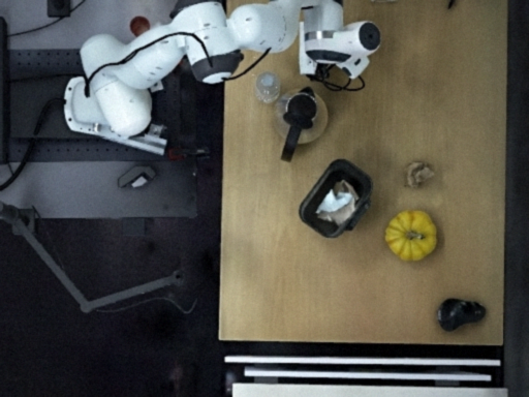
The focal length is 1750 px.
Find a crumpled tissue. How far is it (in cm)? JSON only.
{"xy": [336, 203], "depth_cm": 442.3}
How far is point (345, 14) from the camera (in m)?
4.590
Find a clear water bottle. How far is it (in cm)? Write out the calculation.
Pixel: (265, 95)
Edge pixels: (255, 87), (279, 87)
Span in the image = 279 - 255 = 24 px
Physical span ~ 6.2 cm
Distance = focal length * physical span / span in the image = 1750 * 6.2 / 24 = 452.1 cm
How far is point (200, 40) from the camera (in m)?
3.897
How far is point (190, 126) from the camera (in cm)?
460.2
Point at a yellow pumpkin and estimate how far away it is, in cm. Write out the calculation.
Pixel: (411, 239)
Edge pixels: (385, 235), (435, 235)
Span in the image = 435 - 385 = 50 px
Physical span ~ 12.8 cm
Distance = focal length * physical span / span in the image = 1750 * 12.8 / 50 = 448.0 cm
